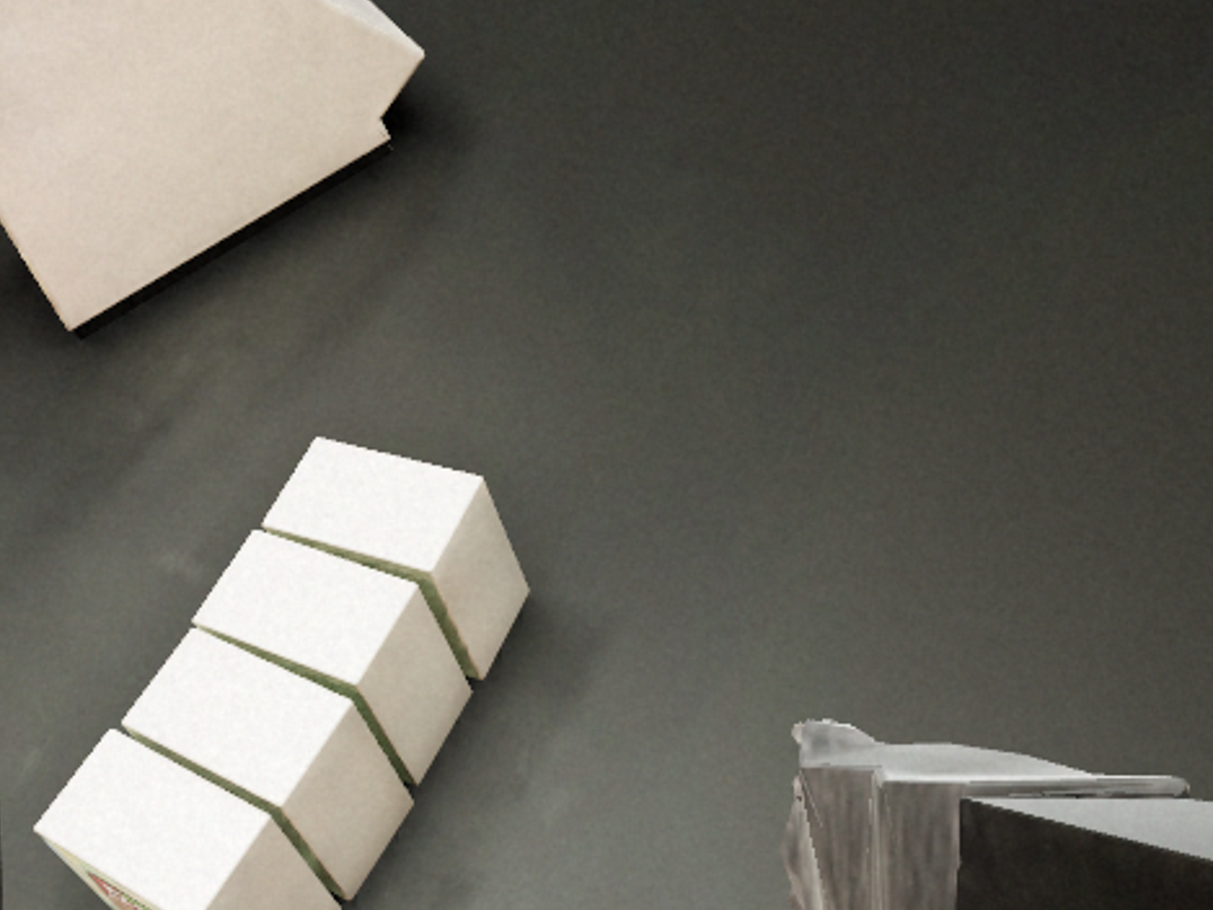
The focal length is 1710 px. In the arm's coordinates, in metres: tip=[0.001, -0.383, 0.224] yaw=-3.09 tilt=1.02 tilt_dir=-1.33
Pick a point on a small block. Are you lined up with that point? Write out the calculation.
Small block: pixel (223, 890)
Where the gripper would land if it went straight down: below the picture
Error right in the picture ~ -0.065 m
Error up in the picture ~ 0.058 m
Picture right, in the arm's axes = (cos(yaw), sin(yaw)) = (cos(-3.09), sin(-3.09)) = (-0.999, -0.052)
Picture up, in the arm's axes = (-sin(yaw), cos(yaw)) = (0.052, -0.999)
Move = error right * picture right + error up * picture up = -0.065 * (-0.999, -0.052) + 0.058 * (0.052, -0.999) = (0.068, -0.055) m
Goal = tip + move = (0.001, -0.383) + (0.068, -0.055) = (0.069, -0.438) m
Distance to move = sqrt(0.068**2 + (-0.055)**2) = 0.087 m
Lined up (within 0.02 m)? 0.087 >= 0.02, so no
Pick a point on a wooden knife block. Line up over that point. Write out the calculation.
Wooden knife block: pixel (109, 21)
Where the gripper would land if it went straight down: below the picture
Error right in the picture ~ -0.089 m
Error up in the picture ~ 0.244 m
Picture right, in the arm's axes = (cos(yaw), sin(yaw)) = (cos(-3.09), sin(-3.09)) = (-0.999, -0.052)
Picture up, in the arm's axes = (-sin(yaw), cos(yaw)) = (0.052, -0.999)
Move = error right * picture right + error up * picture up = -0.089 * (-0.999, -0.052) + 0.244 * (0.052, -0.999) = (0.102, -0.239) m
Goal = tip + move = (0.001, -0.383) + (0.102, -0.239) = (0.103, -0.622) m
Distance to move = sqrt(0.102**2 + (-0.239)**2) = 0.260 m
Lined up before moving (within 0.02 m)? 0.260 >= 0.02, so no
